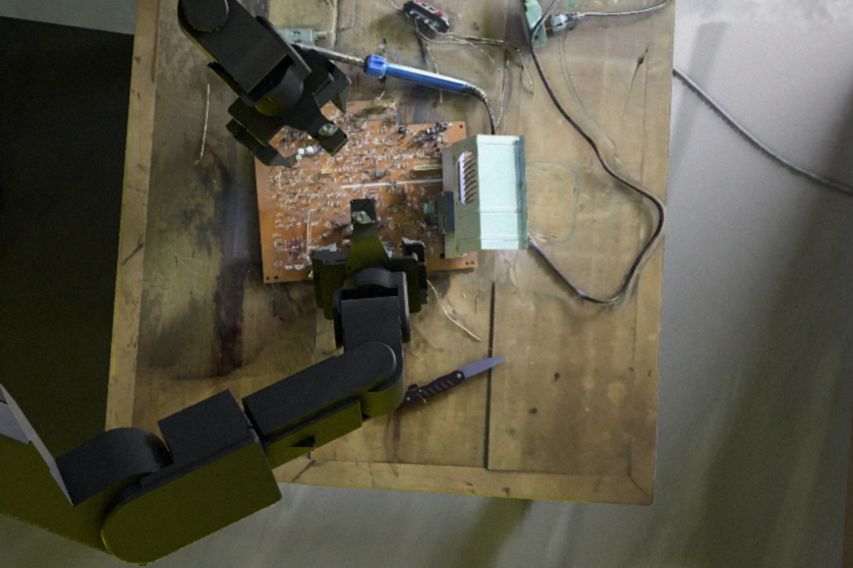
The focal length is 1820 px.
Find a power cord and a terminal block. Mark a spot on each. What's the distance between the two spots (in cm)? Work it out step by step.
Power cord: pixel (578, 293), depth ≈ 205.1 cm
Terminal block: pixel (436, 21), depth ≈ 206.6 cm
Gap across the image ≈ 34.8 cm
Depth gap = 206.6 - 205.1 = 1.5 cm
Straight-line distance = sqrt(gap across the image^2 + depth gap^2) = sqrt(34.8^2 + 1.5^2) = 34.8 cm
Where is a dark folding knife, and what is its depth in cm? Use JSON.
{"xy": [417, 393], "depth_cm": 202.5}
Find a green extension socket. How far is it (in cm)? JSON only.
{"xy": [531, 9], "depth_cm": 205.5}
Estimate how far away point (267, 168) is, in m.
2.040
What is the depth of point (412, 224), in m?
2.046
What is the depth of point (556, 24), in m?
2.062
